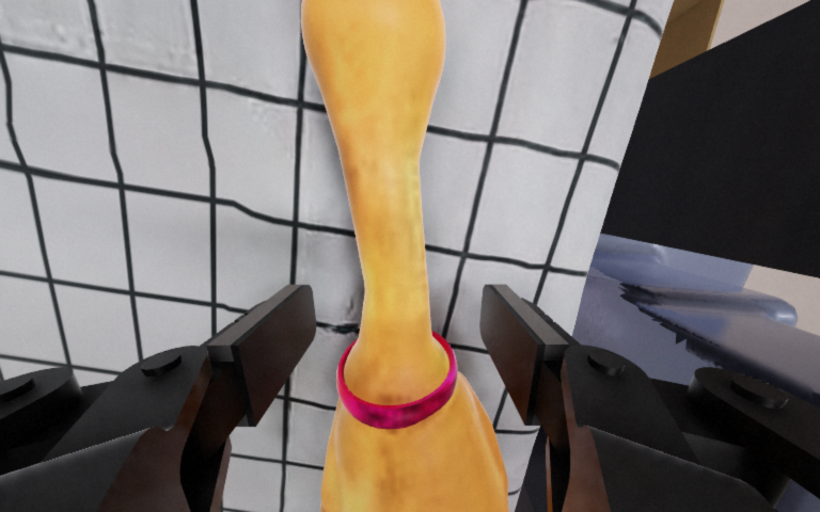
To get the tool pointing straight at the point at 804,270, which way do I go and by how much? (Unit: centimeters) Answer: Right 20.2 cm and up 0.4 cm.
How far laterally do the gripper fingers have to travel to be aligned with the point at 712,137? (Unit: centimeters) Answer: Right 21.1 cm.
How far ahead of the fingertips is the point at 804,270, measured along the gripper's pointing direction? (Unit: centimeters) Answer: 3.4 cm.
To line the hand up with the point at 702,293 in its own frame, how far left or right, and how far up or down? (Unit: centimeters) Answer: Right 34.2 cm and down 7.3 cm.
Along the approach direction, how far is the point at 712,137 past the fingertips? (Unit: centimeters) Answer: 9.9 cm.
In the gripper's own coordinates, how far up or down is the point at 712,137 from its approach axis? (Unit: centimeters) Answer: Up 7.8 cm.
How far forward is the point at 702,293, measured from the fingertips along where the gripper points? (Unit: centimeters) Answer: 17.5 cm.
